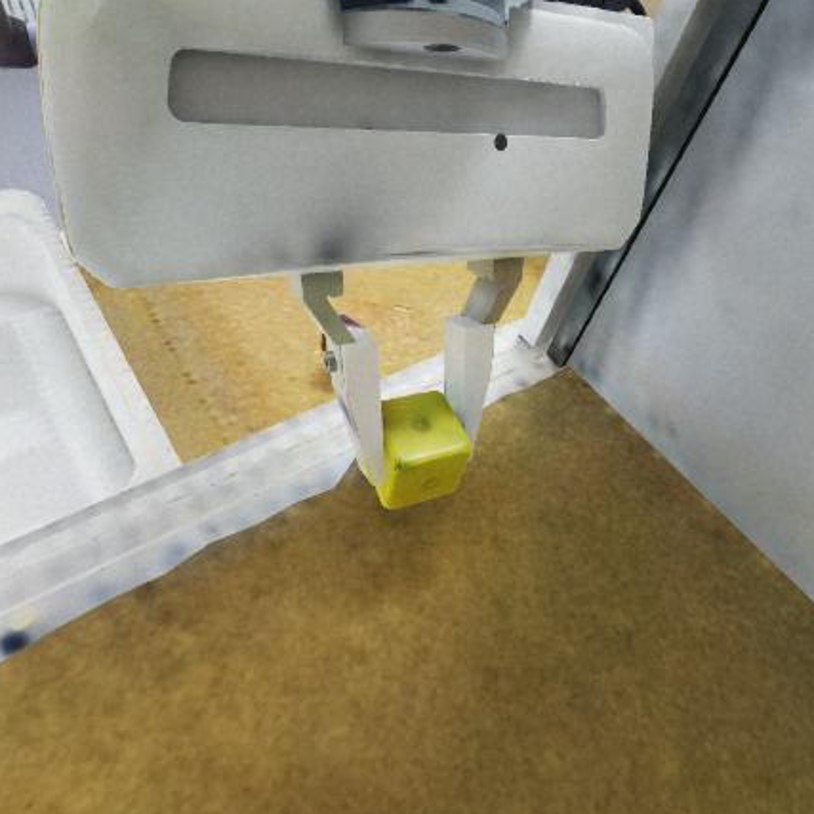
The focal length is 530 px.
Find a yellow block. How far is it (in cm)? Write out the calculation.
Location: (424, 420)
Edges: (409, 395), (430, 499)
Span in the image = √((430 − 409)² + (499 − 395)²) = 106 px
Actual span ≈ 4.7 cm
Depth = focal length × actual span / span in the image = 530 × 4.7 / 106 = 23.5 cm
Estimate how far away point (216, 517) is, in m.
0.244
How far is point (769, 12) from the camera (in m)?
0.202
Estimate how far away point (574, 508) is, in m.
0.286
